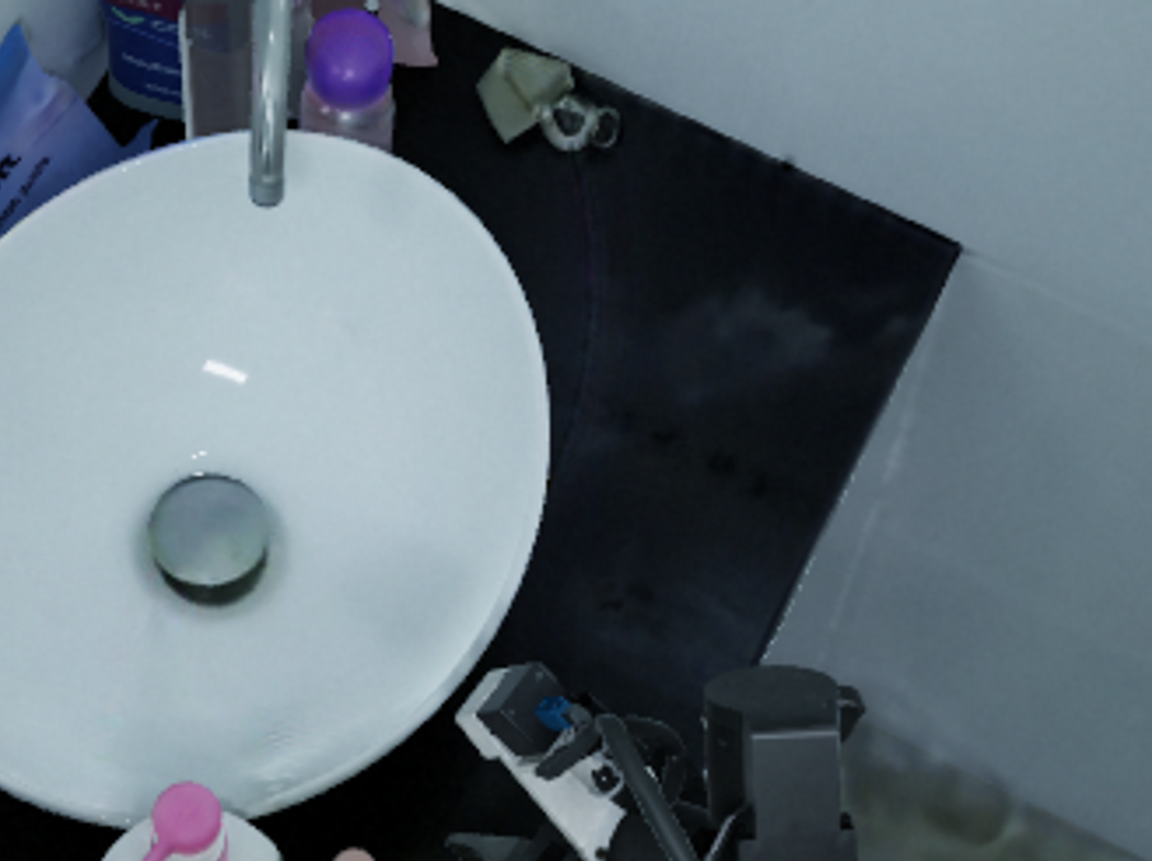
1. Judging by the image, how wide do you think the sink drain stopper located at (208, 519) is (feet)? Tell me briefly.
Close to 0.2 feet.
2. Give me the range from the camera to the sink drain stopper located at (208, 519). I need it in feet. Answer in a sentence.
I'd say 5.5 feet.
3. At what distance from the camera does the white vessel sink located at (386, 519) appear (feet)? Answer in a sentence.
The camera is 5.5 feet from the white vessel sink located at (386, 519).
